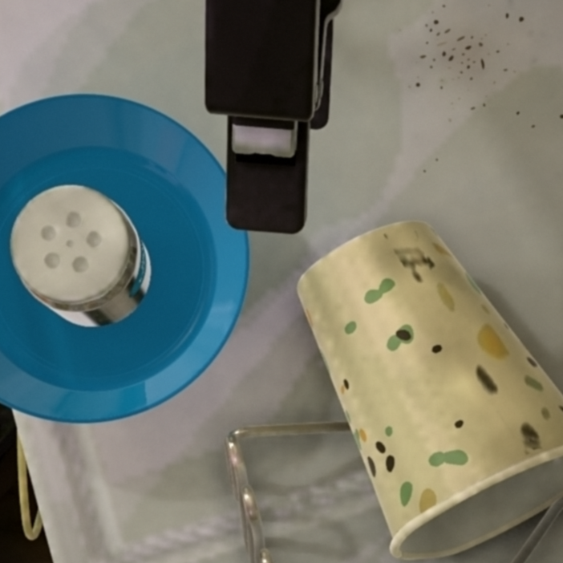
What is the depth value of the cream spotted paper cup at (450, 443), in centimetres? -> approximately 59.2 cm
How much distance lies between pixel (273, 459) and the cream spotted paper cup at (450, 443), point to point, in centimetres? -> approximately 10.8 cm
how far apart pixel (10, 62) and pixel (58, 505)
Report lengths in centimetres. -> approximately 17.2 cm
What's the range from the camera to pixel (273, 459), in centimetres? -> approximately 68.1 cm
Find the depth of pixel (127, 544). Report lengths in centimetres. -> approximately 67.8 cm
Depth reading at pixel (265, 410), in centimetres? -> approximately 68.3 cm
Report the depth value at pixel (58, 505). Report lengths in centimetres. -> approximately 67.9 cm
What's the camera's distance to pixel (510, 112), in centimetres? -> approximately 69.6 cm
